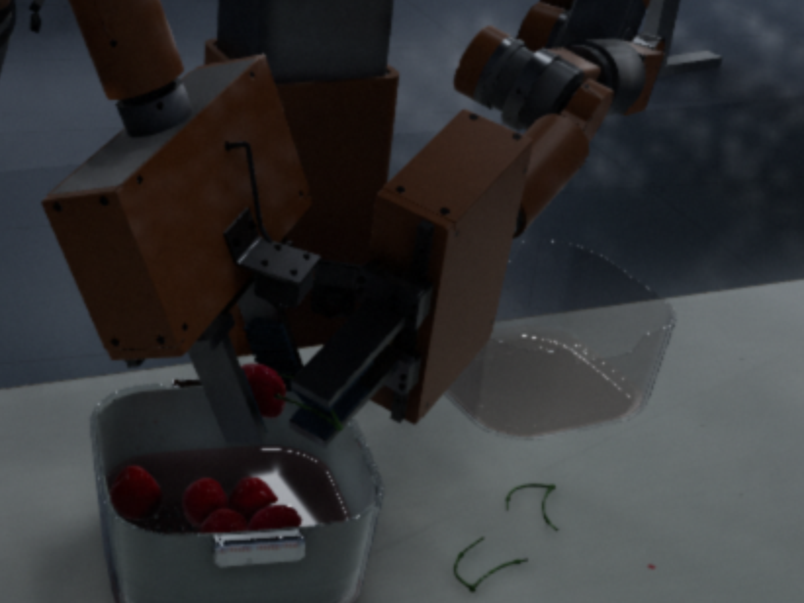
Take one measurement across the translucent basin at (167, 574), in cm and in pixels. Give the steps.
Real span: about 14.6 cm
Edge pixels: (99, 510), (379, 510)
Span in pixels = 379 - 99 = 280 px
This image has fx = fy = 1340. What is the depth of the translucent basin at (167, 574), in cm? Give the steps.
Distance = focal length * real span / span in pixels = 1340 * 14.6 / 280 = 69.9 cm
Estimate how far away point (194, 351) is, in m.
0.663
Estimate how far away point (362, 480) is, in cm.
74.9
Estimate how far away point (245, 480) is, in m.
0.785
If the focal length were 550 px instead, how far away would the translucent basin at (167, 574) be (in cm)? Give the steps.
Distance = focal length * real span / span in pixels = 550 * 14.6 / 280 = 28.7 cm
